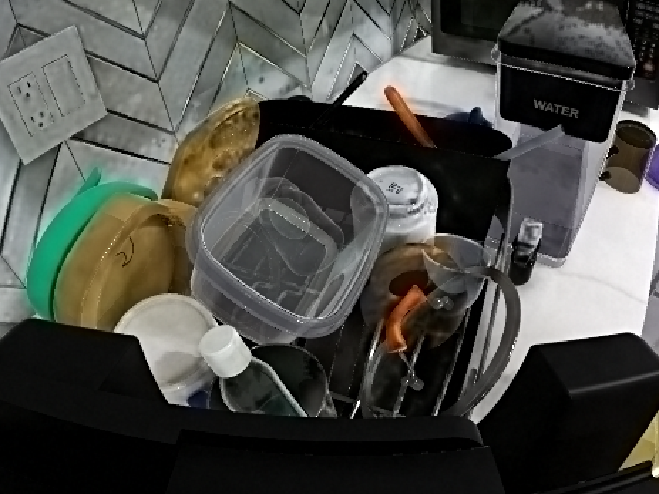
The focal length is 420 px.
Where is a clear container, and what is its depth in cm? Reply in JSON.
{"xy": [292, 248], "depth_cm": 33.9}
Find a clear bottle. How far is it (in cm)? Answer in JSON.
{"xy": [242, 373], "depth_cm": 21.2}
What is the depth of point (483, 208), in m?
0.390
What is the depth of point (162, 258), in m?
0.339
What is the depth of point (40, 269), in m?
0.242
